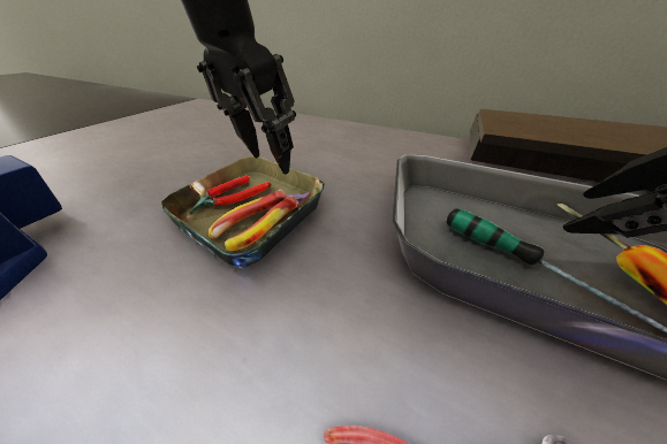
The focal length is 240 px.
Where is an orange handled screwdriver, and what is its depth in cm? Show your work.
Pixel: (647, 258)
Edge pixels: (630, 275), (652, 247)
Size in the image = √((652 − 630)² + (275 − 247)²) = 36 px
Actual size ≈ 3.3 cm
Depth = focal length × actual size / size in the image = 240 × 3.3 / 36 = 22.0 cm
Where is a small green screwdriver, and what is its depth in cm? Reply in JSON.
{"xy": [474, 229], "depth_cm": 29.3}
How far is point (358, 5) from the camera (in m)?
0.695
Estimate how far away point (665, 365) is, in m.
0.176
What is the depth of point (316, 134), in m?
0.635
